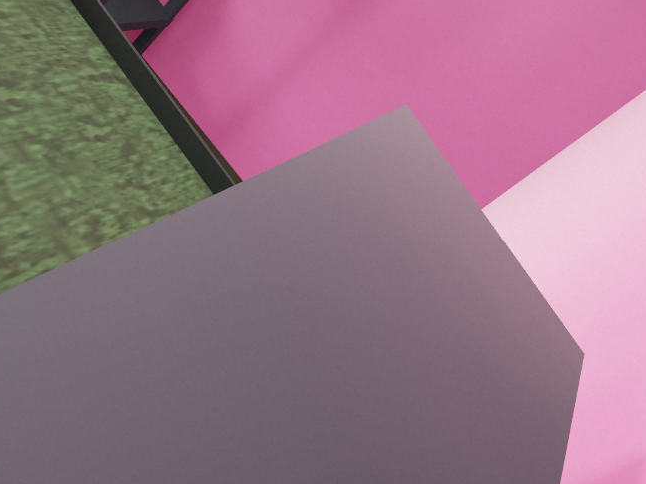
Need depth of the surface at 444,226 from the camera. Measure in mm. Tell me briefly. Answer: The surface at 444,226 sits 246 millimeters from the camera.
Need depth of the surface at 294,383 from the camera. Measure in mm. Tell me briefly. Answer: The surface at 294,383 sits 145 millimeters from the camera.
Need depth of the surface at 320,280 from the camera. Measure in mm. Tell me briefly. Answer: The surface at 320,280 sits 171 millimeters from the camera.
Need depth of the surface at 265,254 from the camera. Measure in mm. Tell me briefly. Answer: The surface at 265,254 sits 160 millimeters from the camera.
